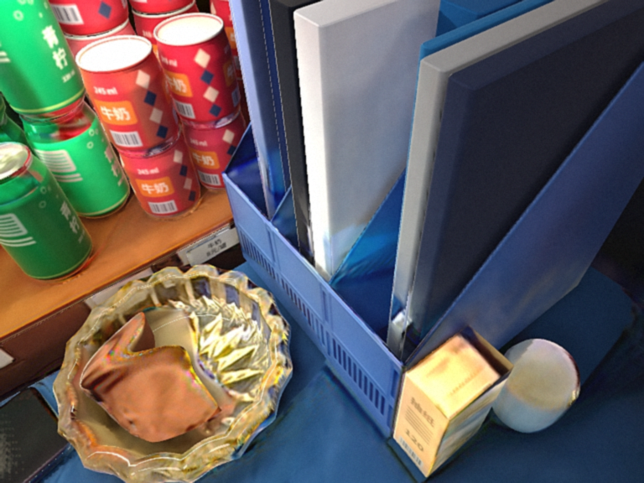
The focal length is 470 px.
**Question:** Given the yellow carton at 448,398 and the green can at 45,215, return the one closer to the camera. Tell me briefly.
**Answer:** The yellow carton is nearer.

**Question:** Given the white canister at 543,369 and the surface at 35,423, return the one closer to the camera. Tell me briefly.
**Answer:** The white canister at 543,369 is nearer.

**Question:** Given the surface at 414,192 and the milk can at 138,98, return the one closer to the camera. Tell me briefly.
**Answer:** The surface at 414,192 is nearer.

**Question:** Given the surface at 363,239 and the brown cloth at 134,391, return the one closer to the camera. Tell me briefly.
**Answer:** The surface at 363,239 is nearer.

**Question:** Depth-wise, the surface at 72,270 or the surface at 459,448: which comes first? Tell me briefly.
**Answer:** Closer: the surface at 459,448

